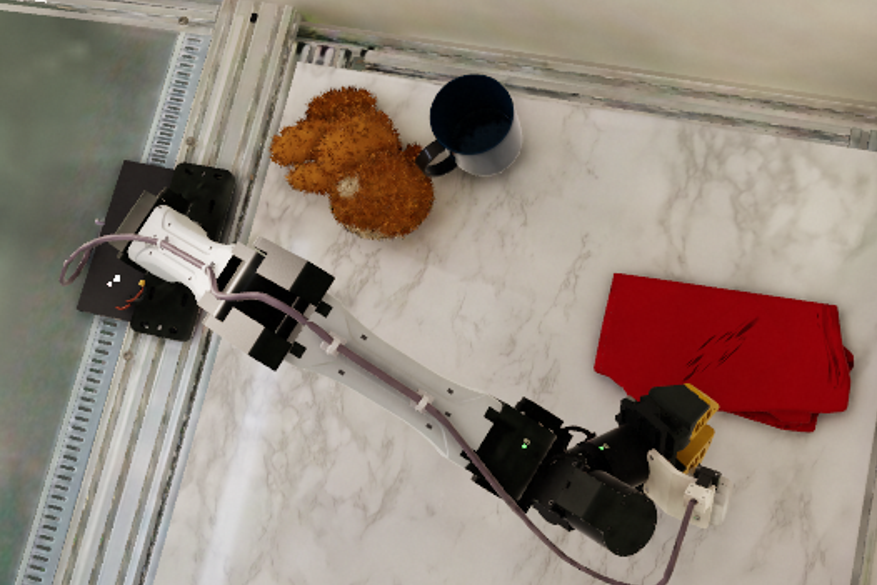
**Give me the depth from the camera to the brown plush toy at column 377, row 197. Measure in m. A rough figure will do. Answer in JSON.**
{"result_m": 1.3}

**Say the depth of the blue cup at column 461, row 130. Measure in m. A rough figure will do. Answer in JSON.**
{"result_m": 1.3}

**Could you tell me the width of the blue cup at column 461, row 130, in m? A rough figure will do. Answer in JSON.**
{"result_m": 0.1}

